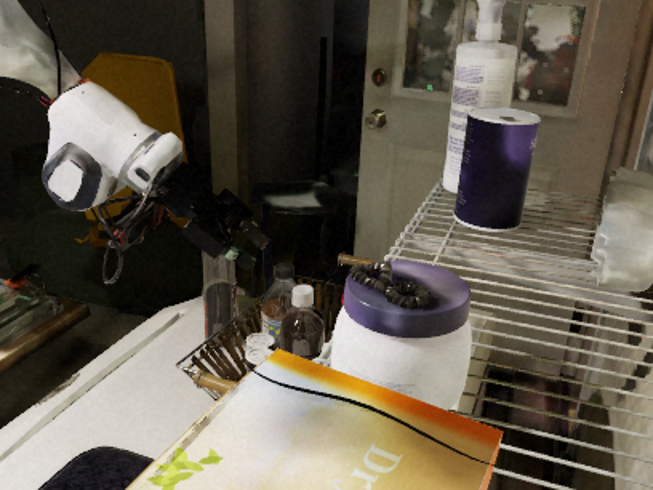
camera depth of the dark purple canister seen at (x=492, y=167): 75.9 cm.
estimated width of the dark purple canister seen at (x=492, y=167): 8.2 cm.
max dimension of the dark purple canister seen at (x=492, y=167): 15.8 cm.
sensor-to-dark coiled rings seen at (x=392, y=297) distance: 42.6 cm.
